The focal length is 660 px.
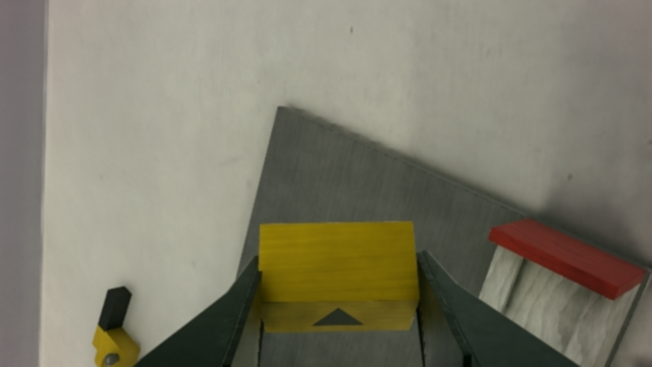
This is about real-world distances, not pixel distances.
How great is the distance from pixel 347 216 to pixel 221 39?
0.162 meters

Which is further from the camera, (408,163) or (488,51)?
(408,163)

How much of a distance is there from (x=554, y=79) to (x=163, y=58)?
29.9 cm

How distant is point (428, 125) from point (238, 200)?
157 millimetres

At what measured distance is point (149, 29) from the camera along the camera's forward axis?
508 millimetres

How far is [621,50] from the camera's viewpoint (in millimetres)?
294

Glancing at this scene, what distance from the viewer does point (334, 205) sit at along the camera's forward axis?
392 mm

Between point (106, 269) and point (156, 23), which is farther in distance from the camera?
point (106, 269)

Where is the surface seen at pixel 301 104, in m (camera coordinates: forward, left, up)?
(0.415, 0.016, 0.049)

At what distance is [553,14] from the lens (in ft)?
1.023

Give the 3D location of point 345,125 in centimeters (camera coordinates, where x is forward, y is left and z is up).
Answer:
(39.3, -1.2, 3.4)

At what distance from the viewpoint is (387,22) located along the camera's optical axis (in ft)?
1.216

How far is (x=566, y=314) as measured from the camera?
289 mm

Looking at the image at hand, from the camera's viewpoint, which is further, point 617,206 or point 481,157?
point 481,157

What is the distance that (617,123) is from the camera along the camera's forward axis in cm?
29.7

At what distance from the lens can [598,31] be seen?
29.9cm

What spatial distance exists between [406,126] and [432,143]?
18 millimetres
